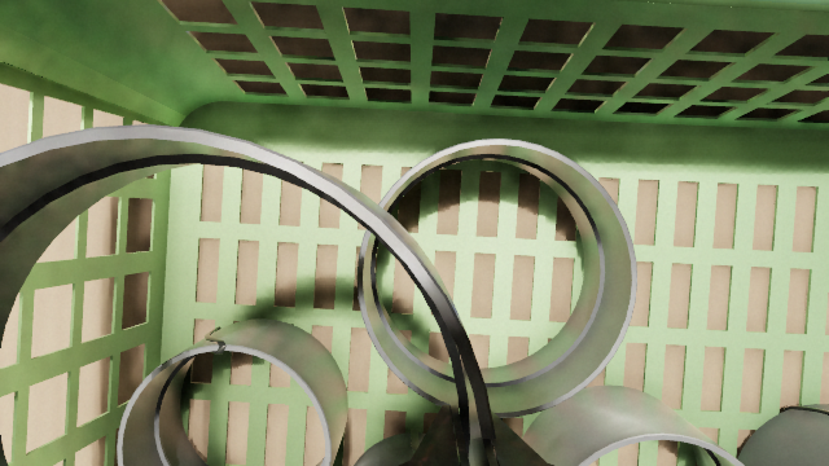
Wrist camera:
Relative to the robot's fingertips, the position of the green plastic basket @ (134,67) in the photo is higher.
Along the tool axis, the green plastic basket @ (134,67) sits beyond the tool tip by 14.2 cm.
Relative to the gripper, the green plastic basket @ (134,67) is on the left.
